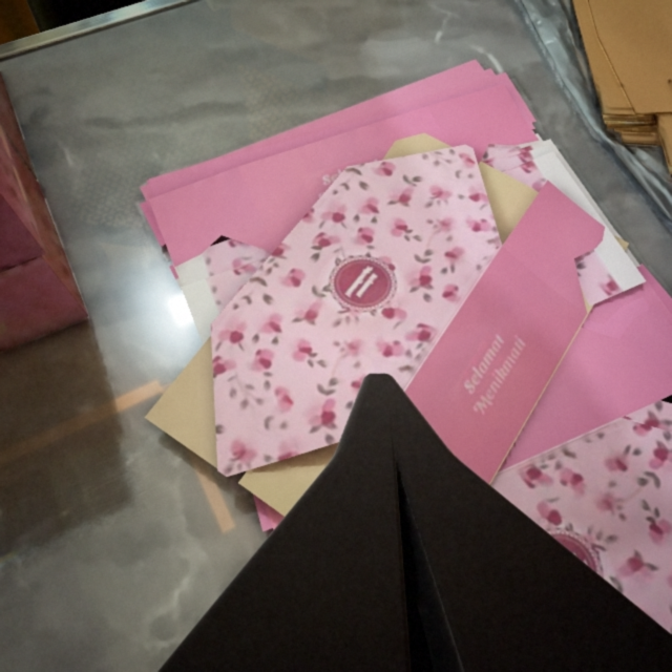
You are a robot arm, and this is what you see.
1. does the point at (576, 414) sit closer to the lens than the brown cardboard blank seen at (610, 99) does
(yes/no)
Yes
2. does the point at (209, 561) sit closer to the lens than the point at (465, 236) does
(yes/no)
Yes
3. does the point at (200, 313) sit closer to the lens than the point at (359, 108) does
(yes/no)
Yes
